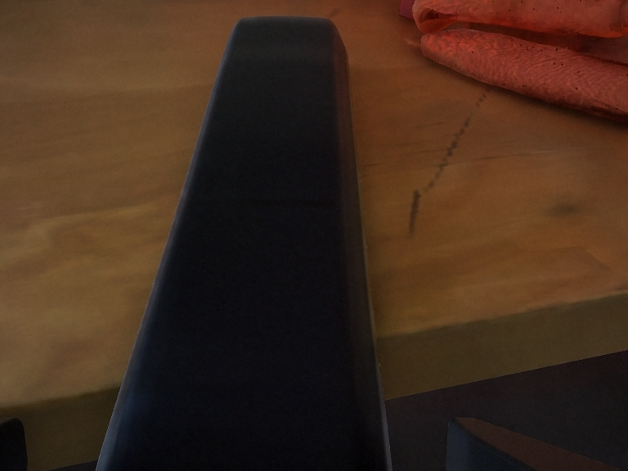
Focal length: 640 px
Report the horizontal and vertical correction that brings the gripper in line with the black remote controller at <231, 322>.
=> Left 0.0 inches; up 0.7 inches.
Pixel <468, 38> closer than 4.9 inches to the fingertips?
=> No.
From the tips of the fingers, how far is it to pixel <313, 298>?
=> 1.1 inches.
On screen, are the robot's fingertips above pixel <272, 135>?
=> No.
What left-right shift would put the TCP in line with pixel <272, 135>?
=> Right 0.1 inches.
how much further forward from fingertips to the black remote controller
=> 0.3 inches.
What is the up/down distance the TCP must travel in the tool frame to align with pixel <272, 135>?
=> Up 1.7 inches.
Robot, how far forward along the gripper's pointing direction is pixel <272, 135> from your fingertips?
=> 2.7 inches.
